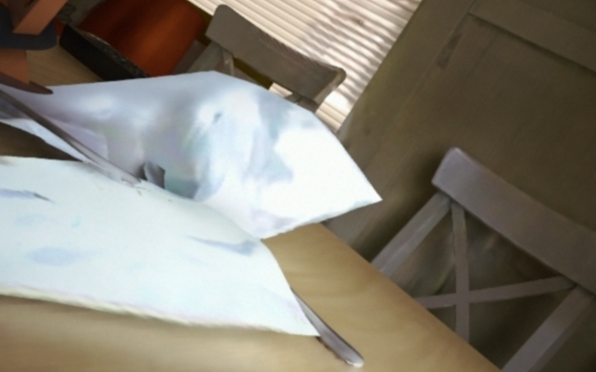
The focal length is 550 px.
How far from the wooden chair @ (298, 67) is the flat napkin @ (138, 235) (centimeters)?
108.1 cm
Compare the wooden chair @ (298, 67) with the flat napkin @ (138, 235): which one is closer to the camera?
the flat napkin
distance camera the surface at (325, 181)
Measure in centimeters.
39.2 cm
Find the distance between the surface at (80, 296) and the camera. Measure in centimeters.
20.2 cm
